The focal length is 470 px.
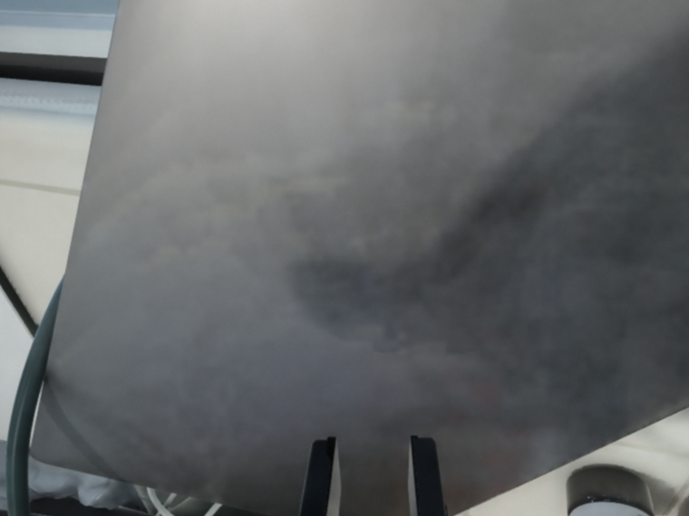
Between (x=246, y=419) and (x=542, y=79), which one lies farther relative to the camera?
(x=246, y=419)

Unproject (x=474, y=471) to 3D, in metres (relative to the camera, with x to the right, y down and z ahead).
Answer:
(0.071, 0.116, 0.244)

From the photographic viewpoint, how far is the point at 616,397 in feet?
0.619

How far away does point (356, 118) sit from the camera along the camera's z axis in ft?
0.385

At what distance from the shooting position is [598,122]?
11.2cm

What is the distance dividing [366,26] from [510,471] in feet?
0.763

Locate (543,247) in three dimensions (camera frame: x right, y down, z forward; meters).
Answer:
(0.061, -0.003, 0.139)

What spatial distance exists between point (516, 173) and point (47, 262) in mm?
281

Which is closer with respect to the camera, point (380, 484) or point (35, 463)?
point (380, 484)

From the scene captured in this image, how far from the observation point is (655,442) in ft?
0.748

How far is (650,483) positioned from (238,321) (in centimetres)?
24.7

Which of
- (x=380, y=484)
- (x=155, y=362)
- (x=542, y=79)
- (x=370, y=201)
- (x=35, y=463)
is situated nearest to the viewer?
(x=542, y=79)

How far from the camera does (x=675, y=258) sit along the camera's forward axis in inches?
5.38

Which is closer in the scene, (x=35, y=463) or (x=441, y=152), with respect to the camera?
(x=441, y=152)

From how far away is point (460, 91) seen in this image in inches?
4.34

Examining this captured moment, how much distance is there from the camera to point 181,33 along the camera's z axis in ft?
0.357

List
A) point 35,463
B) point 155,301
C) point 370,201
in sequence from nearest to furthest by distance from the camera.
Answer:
1. point 370,201
2. point 155,301
3. point 35,463

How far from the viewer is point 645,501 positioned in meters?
0.231

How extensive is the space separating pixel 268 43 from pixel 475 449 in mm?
206

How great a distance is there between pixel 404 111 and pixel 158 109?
0.200 feet

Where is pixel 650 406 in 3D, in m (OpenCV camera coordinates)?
(0.134, 0.065, 0.191)

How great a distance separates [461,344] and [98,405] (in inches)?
6.67

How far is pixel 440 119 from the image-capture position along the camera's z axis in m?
0.115
